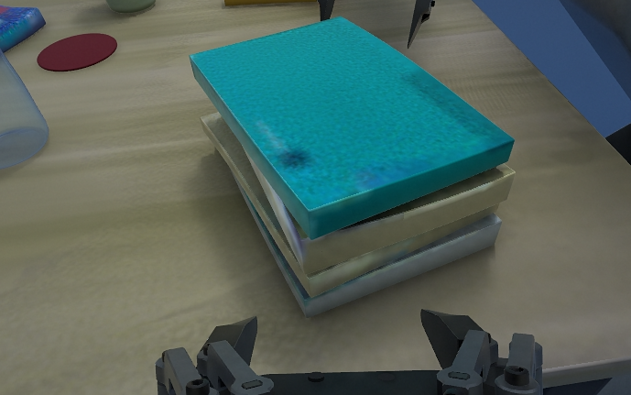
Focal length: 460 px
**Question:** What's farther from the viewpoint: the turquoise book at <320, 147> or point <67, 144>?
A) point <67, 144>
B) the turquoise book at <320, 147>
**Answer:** A)

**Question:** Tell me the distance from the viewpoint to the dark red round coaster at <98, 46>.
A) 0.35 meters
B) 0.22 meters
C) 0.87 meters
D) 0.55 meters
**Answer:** D)

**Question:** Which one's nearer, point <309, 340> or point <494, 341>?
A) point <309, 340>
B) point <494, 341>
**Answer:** B)

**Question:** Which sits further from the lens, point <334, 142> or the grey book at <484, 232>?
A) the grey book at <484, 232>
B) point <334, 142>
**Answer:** A)

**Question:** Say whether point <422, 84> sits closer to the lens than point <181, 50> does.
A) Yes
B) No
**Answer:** A)

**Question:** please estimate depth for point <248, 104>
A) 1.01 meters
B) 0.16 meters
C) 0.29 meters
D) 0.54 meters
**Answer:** C)

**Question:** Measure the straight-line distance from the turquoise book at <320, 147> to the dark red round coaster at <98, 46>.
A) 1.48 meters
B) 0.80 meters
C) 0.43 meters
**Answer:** C)

